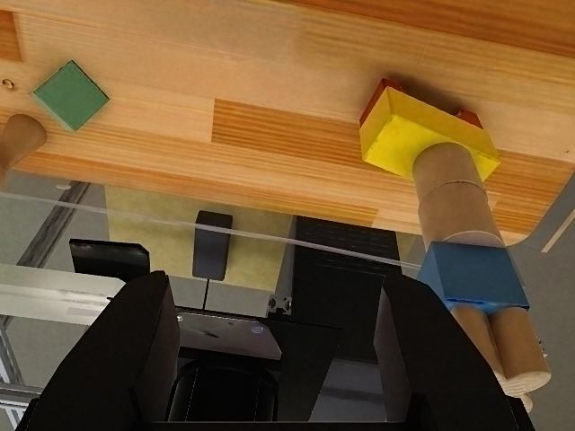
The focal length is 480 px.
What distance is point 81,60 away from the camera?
270 millimetres

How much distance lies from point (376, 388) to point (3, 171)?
49.6 cm

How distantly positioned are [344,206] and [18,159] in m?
0.204

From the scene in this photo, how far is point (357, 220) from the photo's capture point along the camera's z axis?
1.102 feet

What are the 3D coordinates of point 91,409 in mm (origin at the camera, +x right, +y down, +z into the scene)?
(-35, 35, 87)

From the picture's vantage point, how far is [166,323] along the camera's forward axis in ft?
0.379

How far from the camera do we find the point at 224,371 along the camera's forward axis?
1.260 feet

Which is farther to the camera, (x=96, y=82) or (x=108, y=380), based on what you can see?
(x=96, y=82)

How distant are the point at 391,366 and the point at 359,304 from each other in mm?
538

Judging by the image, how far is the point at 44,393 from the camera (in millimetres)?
89

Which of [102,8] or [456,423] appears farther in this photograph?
[102,8]

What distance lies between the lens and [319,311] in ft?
2.022

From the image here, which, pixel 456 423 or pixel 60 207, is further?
pixel 60 207

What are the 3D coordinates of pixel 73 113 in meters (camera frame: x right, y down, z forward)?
(-0.122, -0.058, 0.274)

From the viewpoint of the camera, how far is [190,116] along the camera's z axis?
0.948ft

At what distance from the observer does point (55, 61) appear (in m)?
0.271

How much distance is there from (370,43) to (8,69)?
20.5cm
